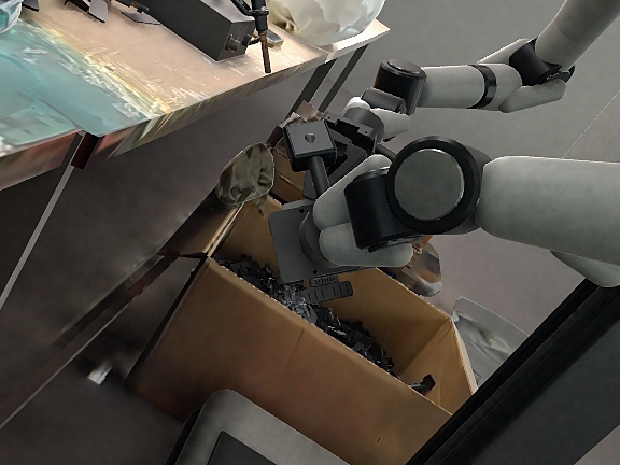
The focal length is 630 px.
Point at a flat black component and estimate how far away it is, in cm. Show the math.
Location: (327, 287)
Edge pixels: (303, 293), (350, 283)
Size in pixels = sqrt((350 - 303)^2 + (293 - 283)^2) = 48 px
Real size: about 5.0 cm
Distance = focal length * real size / size in pixels = 630 * 5.0 / 48 = 65.6 cm
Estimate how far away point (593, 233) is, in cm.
35.2
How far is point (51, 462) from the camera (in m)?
1.051
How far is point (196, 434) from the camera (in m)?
1.036
